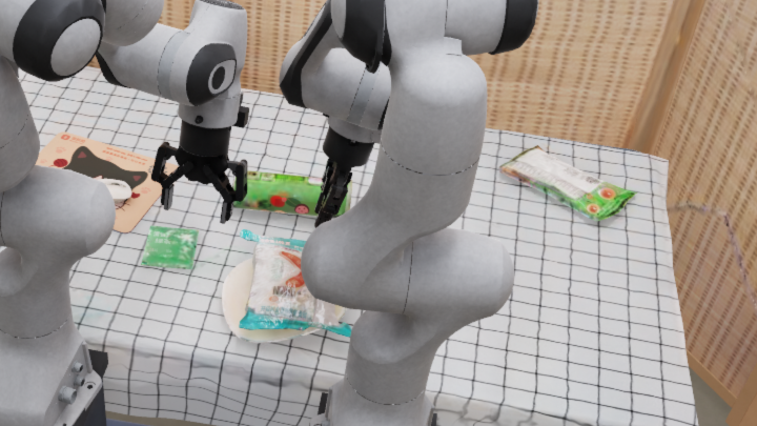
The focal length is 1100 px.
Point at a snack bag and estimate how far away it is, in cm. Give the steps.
Position in the image: (574, 182)
Edge pixels: (513, 157), (621, 209)
Apparent size = sqrt((621 - 513)**2 + (209 - 157)**2) = 120 px
Real size ~ 21.5 cm
Depth = focal length * real size / apparent size = 1100 * 21.5 / 120 = 197.1 cm
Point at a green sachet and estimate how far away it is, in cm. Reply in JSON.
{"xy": [168, 252], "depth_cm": 185.6}
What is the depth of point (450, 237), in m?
1.30
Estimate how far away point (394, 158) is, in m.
1.18
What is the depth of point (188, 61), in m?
1.46
